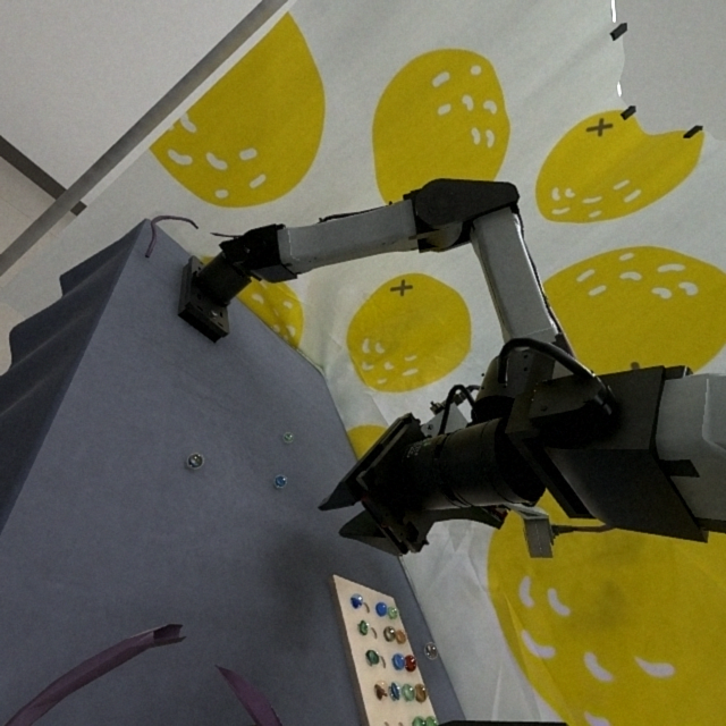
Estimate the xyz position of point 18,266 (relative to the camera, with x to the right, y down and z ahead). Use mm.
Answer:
(-1318, -371, 1386)

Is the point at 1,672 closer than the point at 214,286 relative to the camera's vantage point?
Yes

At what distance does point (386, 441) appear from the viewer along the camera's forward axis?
0.338 m

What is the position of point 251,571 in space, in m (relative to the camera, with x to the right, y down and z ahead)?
(-0.091, 0.169, 0.294)

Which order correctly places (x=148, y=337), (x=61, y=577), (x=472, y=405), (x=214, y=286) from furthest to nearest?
1. (x=214, y=286)
2. (x=148, y=337)
3. (x=472, y=405)
4. (x=61, y=577)

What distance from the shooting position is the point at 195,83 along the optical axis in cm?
59.7

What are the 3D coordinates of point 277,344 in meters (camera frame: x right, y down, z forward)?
(-0.188, -0.041, 0.793)

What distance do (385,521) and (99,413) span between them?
235mm

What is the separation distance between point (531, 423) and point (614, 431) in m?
0.039

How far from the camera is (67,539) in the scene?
0.649 feet

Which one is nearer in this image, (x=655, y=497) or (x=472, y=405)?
(x=655, y=497)

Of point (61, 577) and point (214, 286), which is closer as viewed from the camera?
point (61, 577)

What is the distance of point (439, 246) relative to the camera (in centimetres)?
52.5

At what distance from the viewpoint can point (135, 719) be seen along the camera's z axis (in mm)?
171

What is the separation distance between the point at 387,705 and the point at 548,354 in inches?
12.89

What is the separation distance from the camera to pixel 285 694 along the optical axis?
0.245 meters

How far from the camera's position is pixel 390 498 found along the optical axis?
0.297m

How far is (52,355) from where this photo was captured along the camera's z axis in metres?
0.341

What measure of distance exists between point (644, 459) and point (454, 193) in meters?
0.394

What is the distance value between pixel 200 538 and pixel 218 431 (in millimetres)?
131

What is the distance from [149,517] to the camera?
248 millimetres

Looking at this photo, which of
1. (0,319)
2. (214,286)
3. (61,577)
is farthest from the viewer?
(0,319)

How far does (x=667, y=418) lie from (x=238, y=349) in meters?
0.542
